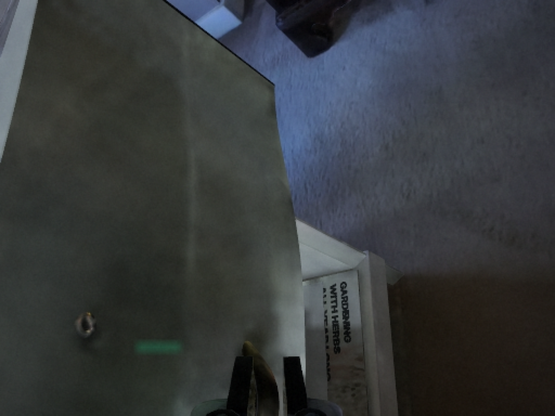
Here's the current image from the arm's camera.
What is the depth value of the magazine at (351, 389)? In cm, please. 61.0
The point at (64, 351) — depth? In cm, please. 14.3
Which is farther from the spot the photo was taken from, the point at (312, 46) or the point at (184, 103)? point at (312, 46)
dist the magazine at (351, 389) to the point at (312, 46)? In cm, please. 75.1
Please verify whether the lens is less than 30 cm from the point at (344, 299). Reply YES or NO. NO
Compare the depth of the point at (272, 222) and the point at (138, 260); which is closer to the camera? point at (138, 260)
Camera-to-point at (119, 341) range? In cm, please. 15.8
